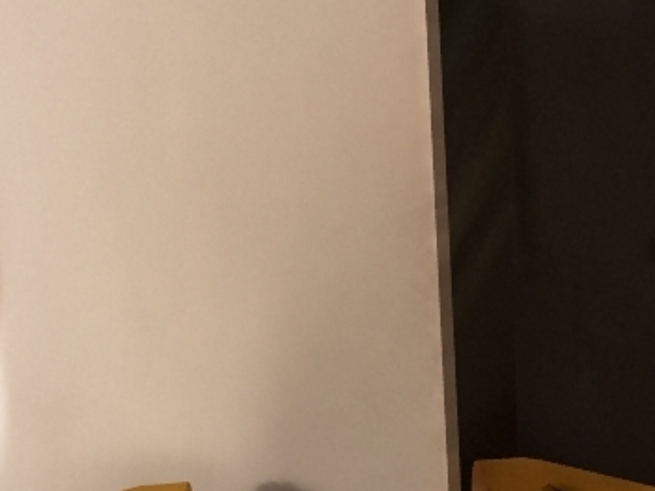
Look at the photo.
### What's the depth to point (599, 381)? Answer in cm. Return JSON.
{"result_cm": 19.8}

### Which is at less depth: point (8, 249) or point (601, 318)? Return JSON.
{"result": "point (8, 249)"}

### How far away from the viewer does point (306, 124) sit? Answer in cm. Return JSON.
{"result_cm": 8.3}

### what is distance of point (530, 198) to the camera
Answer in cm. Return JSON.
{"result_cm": 20.0}

